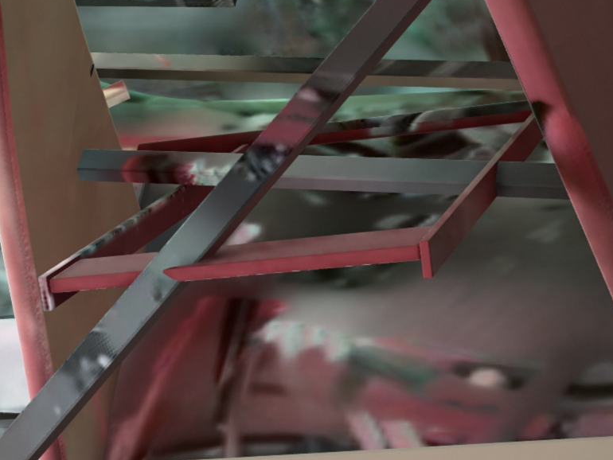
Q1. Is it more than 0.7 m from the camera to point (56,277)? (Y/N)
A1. Y.

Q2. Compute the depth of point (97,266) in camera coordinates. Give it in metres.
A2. 1.3

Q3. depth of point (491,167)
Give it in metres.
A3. 1.4

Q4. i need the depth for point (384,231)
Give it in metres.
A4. 1.3

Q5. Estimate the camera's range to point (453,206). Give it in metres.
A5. 1.3

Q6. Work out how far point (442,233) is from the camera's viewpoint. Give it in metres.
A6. 1.3

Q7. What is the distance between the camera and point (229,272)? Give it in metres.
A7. 1.3

